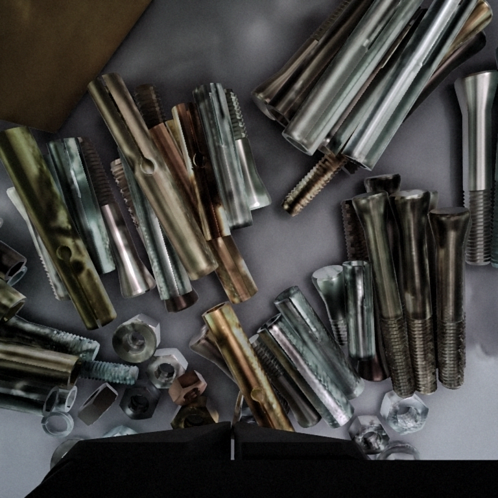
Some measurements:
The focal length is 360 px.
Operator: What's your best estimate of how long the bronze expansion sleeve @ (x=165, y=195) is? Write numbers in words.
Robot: six centimetres
